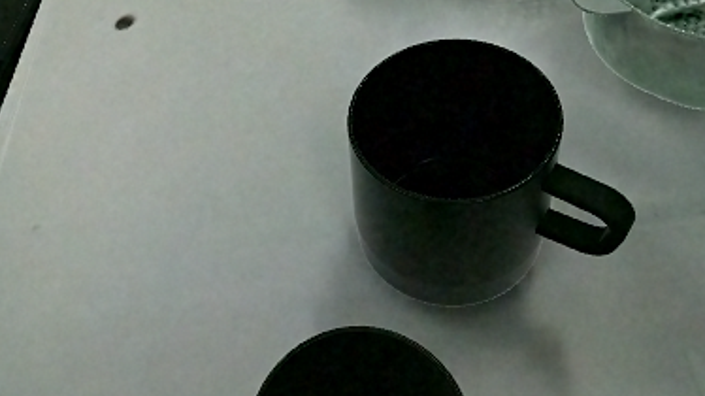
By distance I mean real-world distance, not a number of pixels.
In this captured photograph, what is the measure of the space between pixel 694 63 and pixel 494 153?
0.435 feet

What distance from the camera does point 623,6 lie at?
362 millimetres

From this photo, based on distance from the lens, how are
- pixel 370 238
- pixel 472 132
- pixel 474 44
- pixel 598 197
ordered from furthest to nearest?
pixel 472 132
pixel 370 238
pixel 474 44
pixel 598 197

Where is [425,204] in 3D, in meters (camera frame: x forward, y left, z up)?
(0.275, -0.035, -0.003)

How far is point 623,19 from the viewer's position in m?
0.373

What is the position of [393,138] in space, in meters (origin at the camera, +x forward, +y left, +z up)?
(0.395, -0.028, 0.041)

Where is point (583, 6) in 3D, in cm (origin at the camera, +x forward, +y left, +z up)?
(36.6, -14.8, 12.3)

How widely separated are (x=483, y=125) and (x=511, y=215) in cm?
11.6

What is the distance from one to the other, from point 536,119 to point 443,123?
77mm

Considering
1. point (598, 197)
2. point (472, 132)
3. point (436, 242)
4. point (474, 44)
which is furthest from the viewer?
point (472, 132)

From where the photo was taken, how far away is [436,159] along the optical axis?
427 millimetres

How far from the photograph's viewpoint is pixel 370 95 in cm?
33.0

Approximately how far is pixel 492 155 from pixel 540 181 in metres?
0.131

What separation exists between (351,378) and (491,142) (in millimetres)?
206

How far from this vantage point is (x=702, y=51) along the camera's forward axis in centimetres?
35.1

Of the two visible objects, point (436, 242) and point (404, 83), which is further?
point (404, 83)

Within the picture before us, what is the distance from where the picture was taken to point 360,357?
0.243m

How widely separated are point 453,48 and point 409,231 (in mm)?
112

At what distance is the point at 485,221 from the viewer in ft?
0.932

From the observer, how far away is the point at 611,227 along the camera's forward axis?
280mm

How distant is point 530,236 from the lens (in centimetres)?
32.3

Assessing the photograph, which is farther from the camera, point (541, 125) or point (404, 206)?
point (541, 125)

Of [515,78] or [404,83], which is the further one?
[404,83]
